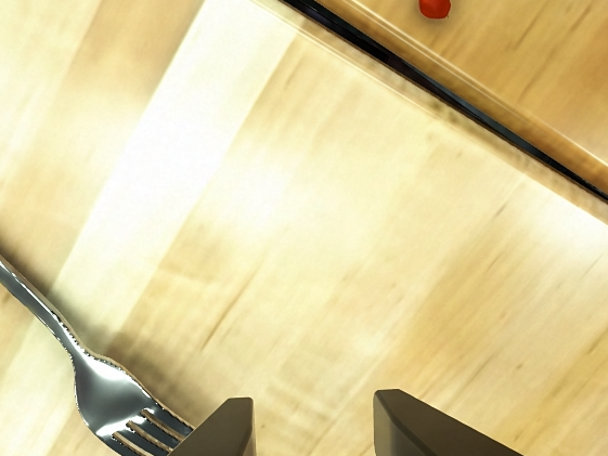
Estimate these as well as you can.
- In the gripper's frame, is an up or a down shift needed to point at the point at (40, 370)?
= down
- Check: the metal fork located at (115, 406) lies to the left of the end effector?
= Yes.
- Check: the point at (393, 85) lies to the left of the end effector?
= No.
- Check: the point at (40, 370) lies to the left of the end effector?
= Yes.
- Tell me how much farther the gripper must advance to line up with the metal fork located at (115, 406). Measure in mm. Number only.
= 97
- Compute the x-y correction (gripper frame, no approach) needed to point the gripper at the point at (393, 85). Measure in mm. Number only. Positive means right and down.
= (31, -52)
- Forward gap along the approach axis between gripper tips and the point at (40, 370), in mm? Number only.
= 118
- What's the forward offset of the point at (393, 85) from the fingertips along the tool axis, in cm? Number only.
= 9.7
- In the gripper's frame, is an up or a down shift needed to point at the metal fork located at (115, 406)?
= down
